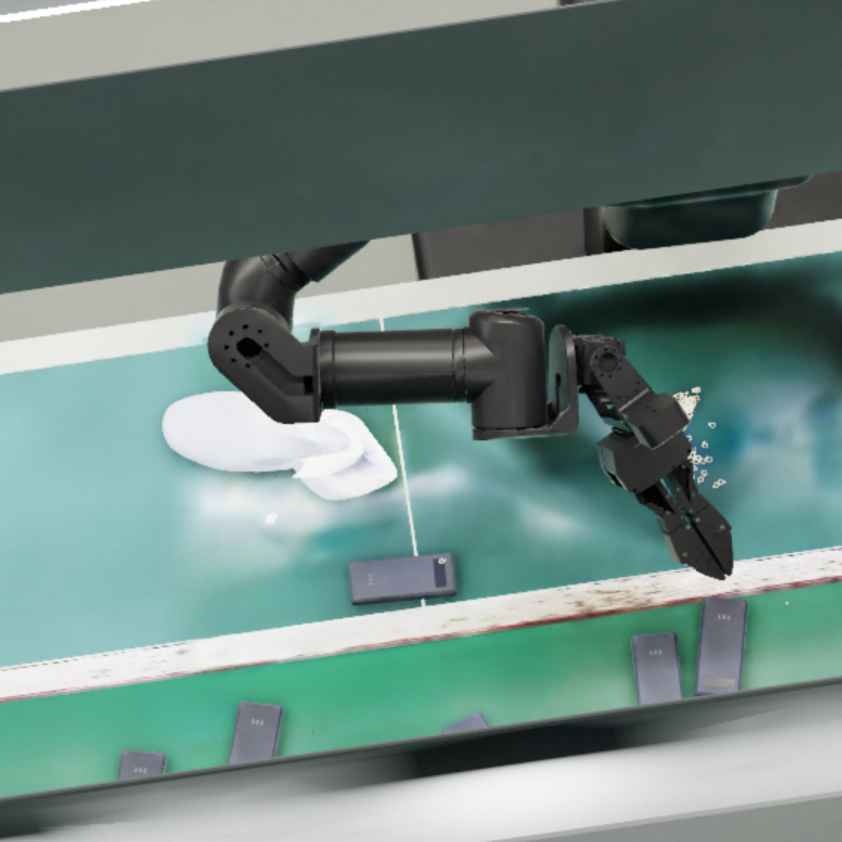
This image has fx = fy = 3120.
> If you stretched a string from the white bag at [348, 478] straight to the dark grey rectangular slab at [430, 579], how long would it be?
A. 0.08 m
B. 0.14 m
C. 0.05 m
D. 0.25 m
B
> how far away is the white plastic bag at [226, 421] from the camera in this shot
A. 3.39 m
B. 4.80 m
A
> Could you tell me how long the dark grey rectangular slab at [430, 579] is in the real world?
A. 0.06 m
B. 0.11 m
B
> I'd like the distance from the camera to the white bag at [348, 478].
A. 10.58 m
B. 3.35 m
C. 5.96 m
B
